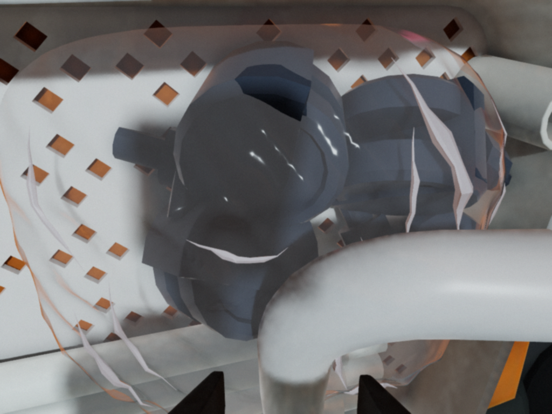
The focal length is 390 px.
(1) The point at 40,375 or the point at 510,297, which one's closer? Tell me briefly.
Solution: Looks like the point at 510,297.
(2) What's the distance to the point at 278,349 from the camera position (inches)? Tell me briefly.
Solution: Approximately 3.4 inches.
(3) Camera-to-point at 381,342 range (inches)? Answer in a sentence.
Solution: The camera is 3.0 inches from the point at 381,342.
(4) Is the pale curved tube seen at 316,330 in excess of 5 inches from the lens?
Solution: no
